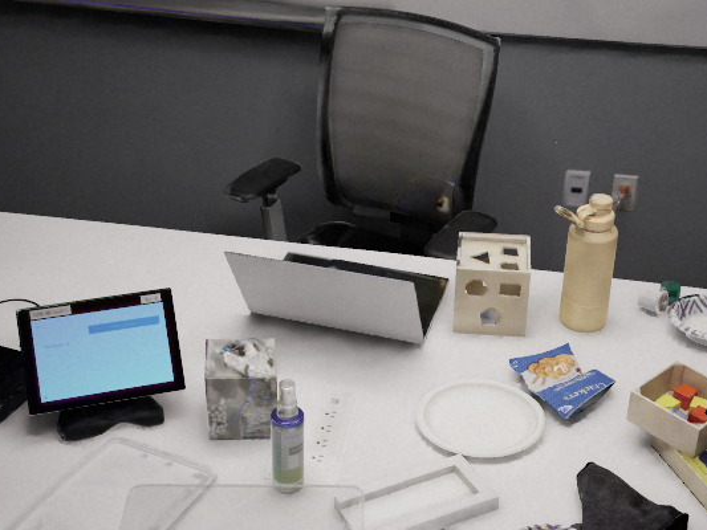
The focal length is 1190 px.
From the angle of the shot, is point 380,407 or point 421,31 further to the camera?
point 421,31

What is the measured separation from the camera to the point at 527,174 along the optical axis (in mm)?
3447

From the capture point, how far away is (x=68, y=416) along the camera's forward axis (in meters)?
1.987

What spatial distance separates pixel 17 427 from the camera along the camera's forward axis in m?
1.984

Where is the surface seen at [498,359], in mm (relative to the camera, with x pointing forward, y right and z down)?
(2166, 263, 173)

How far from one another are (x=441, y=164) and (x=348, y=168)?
0.914ft

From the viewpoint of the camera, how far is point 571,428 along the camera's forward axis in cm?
199.3

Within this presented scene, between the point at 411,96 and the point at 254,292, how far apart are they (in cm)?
102.2

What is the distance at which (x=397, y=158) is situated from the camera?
10.152 feet

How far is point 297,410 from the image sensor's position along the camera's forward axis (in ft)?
5.874

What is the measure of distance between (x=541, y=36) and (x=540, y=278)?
102.3 cm

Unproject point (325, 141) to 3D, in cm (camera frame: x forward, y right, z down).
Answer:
(313.6, -7.3, -32.7)

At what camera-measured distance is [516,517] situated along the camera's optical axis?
5.919 feet

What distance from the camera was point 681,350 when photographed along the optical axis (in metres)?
2.197

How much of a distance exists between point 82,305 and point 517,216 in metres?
1.825

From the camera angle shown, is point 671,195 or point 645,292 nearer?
point 645,292

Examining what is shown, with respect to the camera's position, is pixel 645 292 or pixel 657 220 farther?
pixel 657 220
